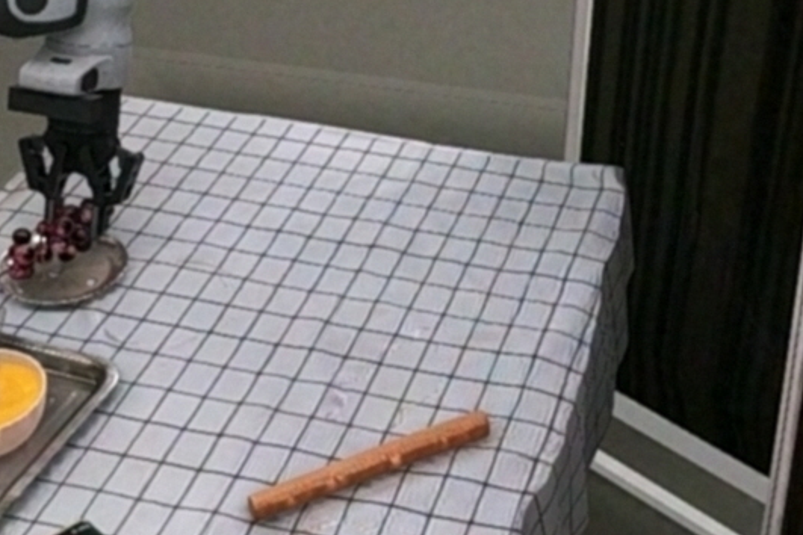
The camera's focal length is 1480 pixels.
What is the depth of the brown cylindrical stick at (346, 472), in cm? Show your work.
Actual size ≈ 23.7 cm
Edge pixels: (249, 508), (488, 420)
Size in the image = sqrt((488 - 249)^2 + (508 - 420)^2) = 255 px
Depth = focal length * actual size / size in the image = 1480 * 23.7 / 255 = 137.6 cm
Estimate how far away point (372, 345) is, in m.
1.549
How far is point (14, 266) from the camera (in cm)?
153.3
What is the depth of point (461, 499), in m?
1.363
